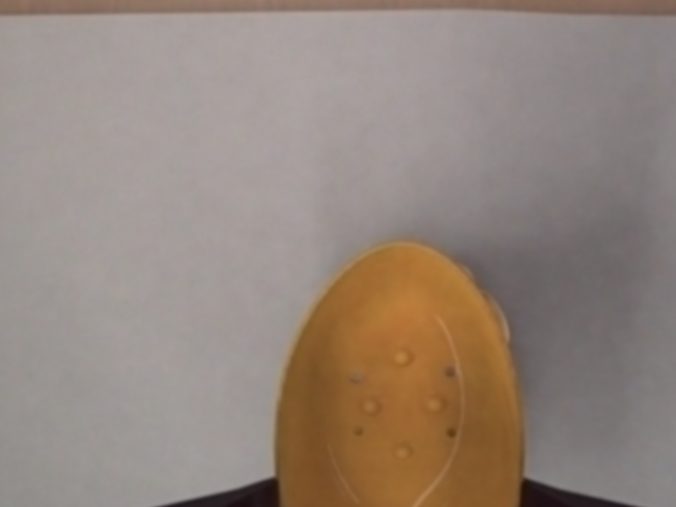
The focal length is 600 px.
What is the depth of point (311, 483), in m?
0.203
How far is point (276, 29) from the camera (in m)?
0.216
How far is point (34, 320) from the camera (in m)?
0.250
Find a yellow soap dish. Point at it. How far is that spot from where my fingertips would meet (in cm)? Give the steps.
Where the fingertips would meet: pixel (397, 495), depth: about 19.1 cm
Yellow soap dish: pixel (403, 325), depth: about 19.6 cm
Ahead = object depth - fingertip depth = 19.6 - 19.1 = 0.5 cm
Right of the fingertips: about 0.2 cm
Down from the fingertips: about -5.3 cm
Straight-line distance = sqrt(ahead^2 + right^2 + down^2) = sqrt(0.5^2 + 0.2^2 + (-5.3)^2) = 5.3 cm
